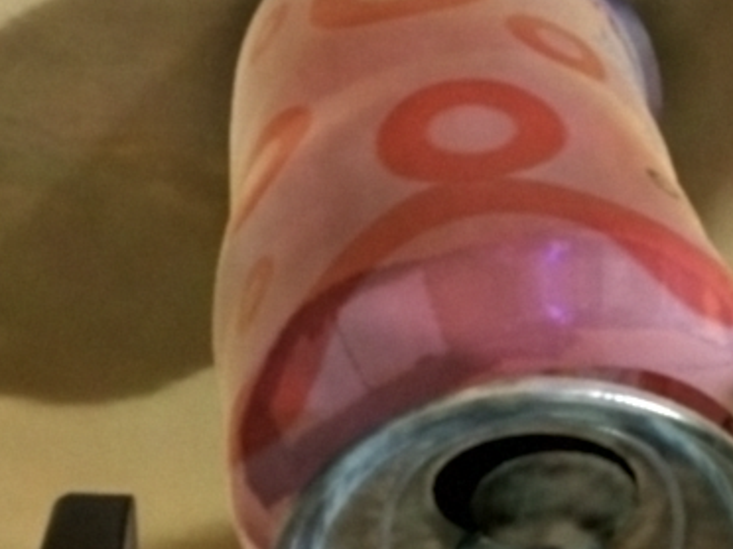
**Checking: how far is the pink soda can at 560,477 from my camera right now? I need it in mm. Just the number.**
178

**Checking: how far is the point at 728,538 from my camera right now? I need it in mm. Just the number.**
184

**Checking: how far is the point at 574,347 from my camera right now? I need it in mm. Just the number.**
173

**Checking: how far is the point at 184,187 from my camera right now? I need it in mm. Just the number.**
291

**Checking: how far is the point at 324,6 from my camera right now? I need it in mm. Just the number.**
235

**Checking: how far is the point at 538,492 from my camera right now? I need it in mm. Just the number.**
179

